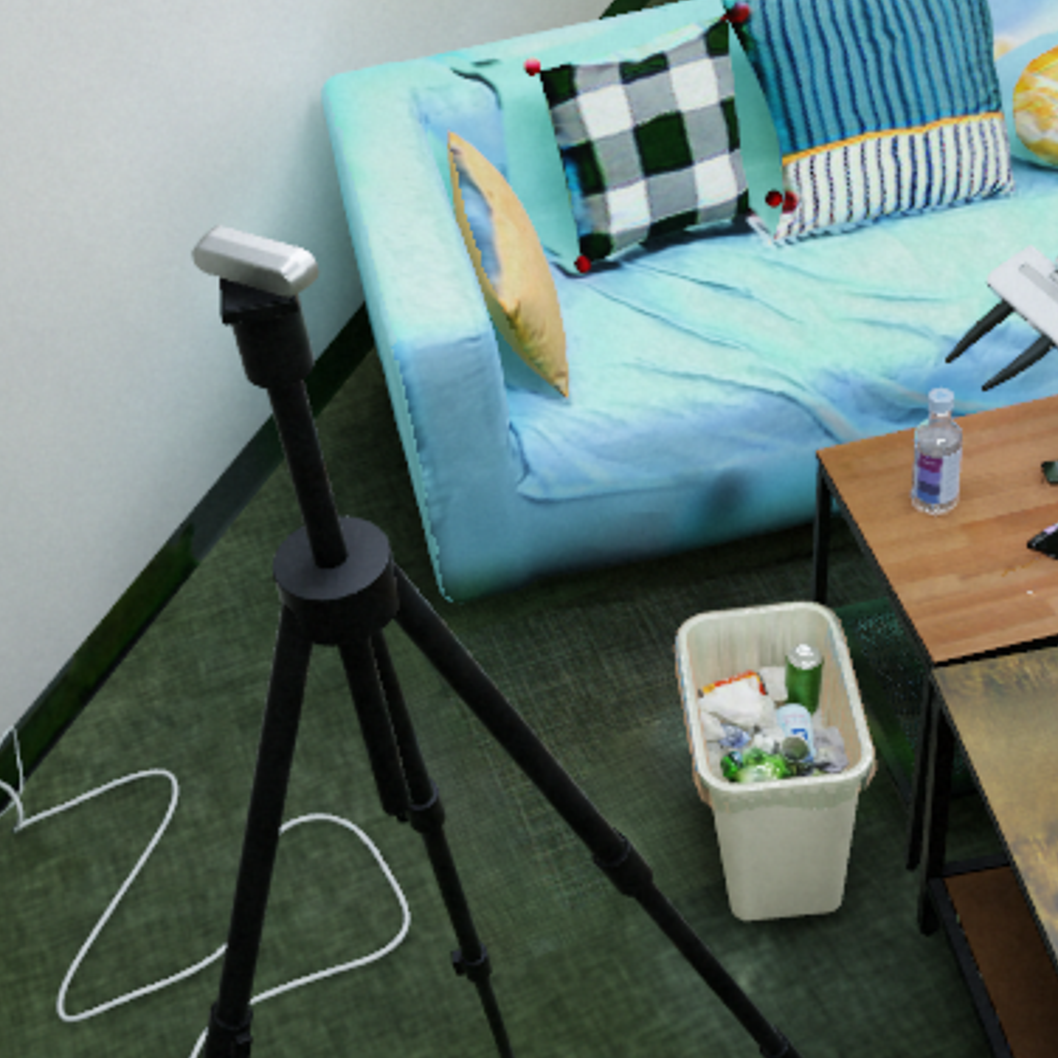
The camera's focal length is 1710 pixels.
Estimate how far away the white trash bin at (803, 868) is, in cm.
250.0
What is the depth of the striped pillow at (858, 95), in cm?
297.9
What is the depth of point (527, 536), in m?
2.884
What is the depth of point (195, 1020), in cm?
255.4
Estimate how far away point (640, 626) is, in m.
3.005
